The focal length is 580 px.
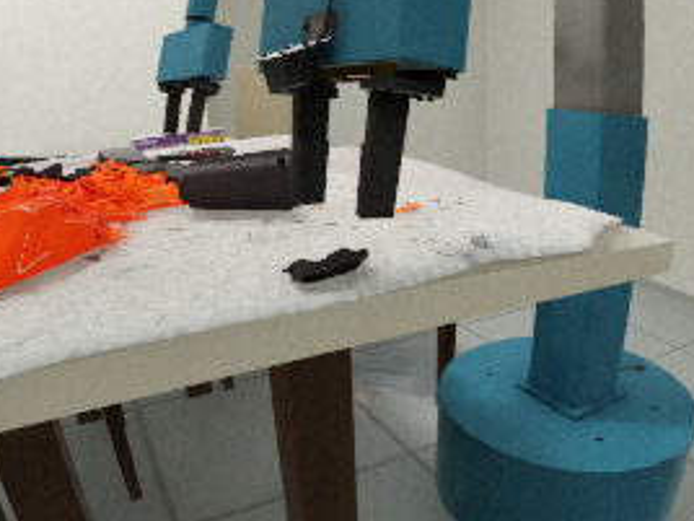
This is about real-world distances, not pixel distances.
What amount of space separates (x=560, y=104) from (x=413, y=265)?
728mm

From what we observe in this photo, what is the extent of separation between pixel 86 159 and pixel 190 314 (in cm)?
71.4

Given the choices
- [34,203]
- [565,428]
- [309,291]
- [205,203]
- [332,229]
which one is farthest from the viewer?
[565,428]

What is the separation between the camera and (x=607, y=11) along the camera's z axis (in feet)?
2.696

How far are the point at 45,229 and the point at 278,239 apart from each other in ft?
0.579

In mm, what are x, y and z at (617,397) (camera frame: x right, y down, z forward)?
(546, 261, 1046)

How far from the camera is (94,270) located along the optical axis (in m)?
0.384

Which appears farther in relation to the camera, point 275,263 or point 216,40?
point 216,40

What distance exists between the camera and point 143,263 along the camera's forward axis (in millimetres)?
395

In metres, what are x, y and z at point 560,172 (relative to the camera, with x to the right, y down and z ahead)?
(0.372, -0.163, 0.965)

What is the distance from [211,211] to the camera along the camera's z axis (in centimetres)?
56.0

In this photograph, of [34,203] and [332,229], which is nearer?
[34,203]

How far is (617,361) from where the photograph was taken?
1040mm

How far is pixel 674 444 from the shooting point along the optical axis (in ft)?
2.929

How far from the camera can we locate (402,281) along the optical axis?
34.2 centimetres

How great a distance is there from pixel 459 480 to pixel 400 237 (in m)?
0.755

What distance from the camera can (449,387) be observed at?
3.750 feet

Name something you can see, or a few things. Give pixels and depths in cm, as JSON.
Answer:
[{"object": "black thread cone", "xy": [226, 177], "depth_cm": 51.3}]
